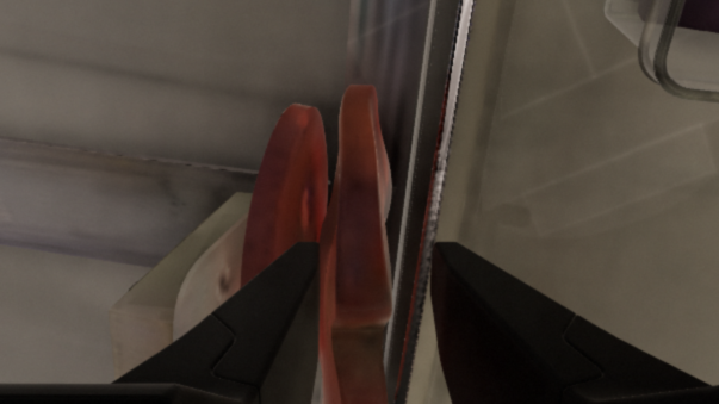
So how far away from us is the red tomato slice at 351,240 in this picture? Answer: 10.9cm
please estimate depth for point 444,175 Answer: 13.7cm
Who's closer to the camera, point 525,53 or point 73,328? Answer: point 525,53
What's the camera's distance to point 704,362? Answer: 18.0cm
